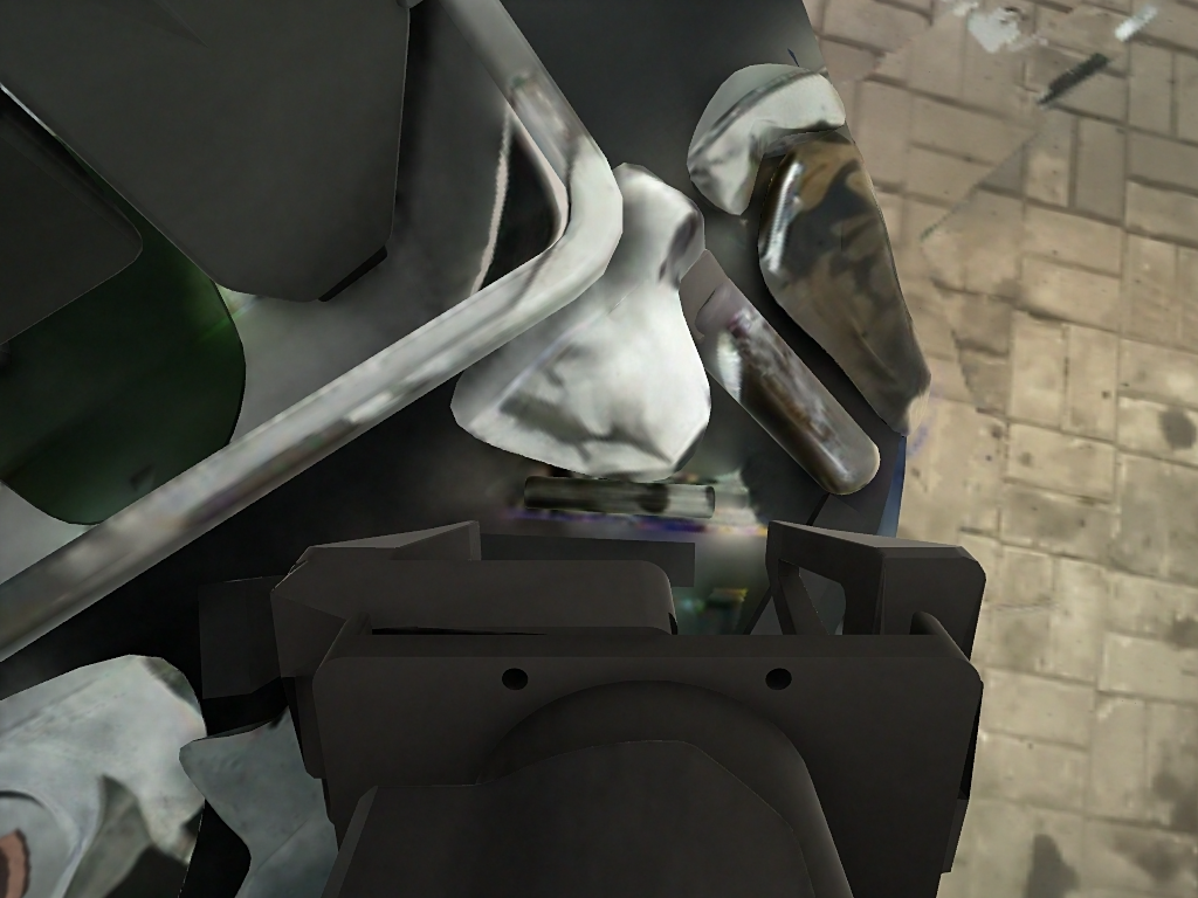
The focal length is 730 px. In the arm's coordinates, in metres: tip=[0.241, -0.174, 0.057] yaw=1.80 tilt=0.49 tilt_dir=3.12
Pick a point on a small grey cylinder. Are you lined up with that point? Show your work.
Small grey cylinder: pixel (639, 494)
Where the gripper would land: (598, 542)
Offset right in the picture ~ 0.011 m
Offset up in the picture ~ 0.016 m
Picture right, in the arm's axes = (cos(yaw), sin(yaw)) = (cos(1.80), sin(1.80)) = (-0.227, 0.974)
Picture up, in the arm's axes = (-sin(yaw), cos(yaw)) = (-0.974, -0.227)
Move = offset right * picture right + offset up * picture up = 0.011 * (-0.227, 0.974) + 0.016 * (-0.974, -0.227) = (-0.018, 0.007) m
New position = tip + move = (0.241, -0.174) + (-0.018, 0.007) = (0.223, -0.167) m
Distance to move = sqrt((-0.018)**2 + 0.007**2) = 0.019 m
Lined up (within 0.02 m)? 0.019 < 0.02, so yes
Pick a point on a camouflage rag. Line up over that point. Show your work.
Camouflage rag: pixel (852, 263)
Where the gripper would land: (598, 542)
Offset right in the picture ~ 0.103 m
Offset up in the picture ~ 0.112 m
Picture right, in the arm's axes = (cos(yaw), sin(yaw)) = (cos(1.80), sin(1.80)) = (-0.227, 0.974)
Picture up, in the arm's axes = (-sin(yaw), cos(yaw)) = (-0.974, -0.227)
Move = offset right * picture right + offset up * picture up = 0.103 * (-0.227, 0.974) + 0.112 * (-0.974, -0.227) = (-0.132, 0.075) m
New position = tip + move = (0.241, -0.174) + (-0.132, 0.075) = (0.109, -0.099) m
Distance to move = sqrt((-0.132)**2 + 0.075**2) = 0.152 m
Lined up before moving (within 0.02 m)? 0.152 >= 0.02, so no
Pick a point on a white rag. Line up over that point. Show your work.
White rag: pixel (755, 131)
Where the gripper would land: (598, 542)
Offset right in the picture ~ 0.061 m
Offset up in the picture ~ 0.162 m
Picture right, in the arm's axes = (cos(yaw), sin(yaw)) = (cos(1.80), sin(1.80)) = (-0.227, 0.974)
Picture up, in the arm's axes = (-sin(yaw), cos(yaw)) = (-0.974, -0.227)
Move = offset right * picture right + offset up * picture up = 0.061 * (-0.227, 0.974) + 0.162 * (-0.974, -0.227) = (-0.172, 0.023) m
New position = tip + move = (0.241, -0.174) + (-0.172, 0.023) = (0.069, -0.151) m
Distance to move = sqrt((-0.172)**2 + 0.023**2) = 0.174 m
Lined up before moving (within 0.02 m)? 0.174 >= 0.02, so no
